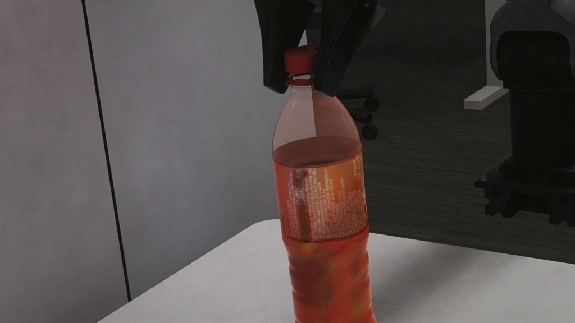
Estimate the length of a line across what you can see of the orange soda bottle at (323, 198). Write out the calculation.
Physical span ≈ 6.0 cm
Endpoints: (278, 202), (365, 195)
Span in the image = √((365 - 278)² + (202 - 195)²) = 87 px
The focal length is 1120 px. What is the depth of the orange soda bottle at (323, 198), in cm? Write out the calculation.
Distance from the camera = focal length × physical span / span in the image = 1120 × 6.0 / 87 = 77.2 cm
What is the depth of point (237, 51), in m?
1.248
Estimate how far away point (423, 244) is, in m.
1.138
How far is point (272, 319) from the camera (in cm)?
100.2
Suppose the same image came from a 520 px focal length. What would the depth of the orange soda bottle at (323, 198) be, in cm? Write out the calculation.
Distance from the camera = focal length × physical span / span in the image = 520 × 6.0 / 87 = 35.9 cm
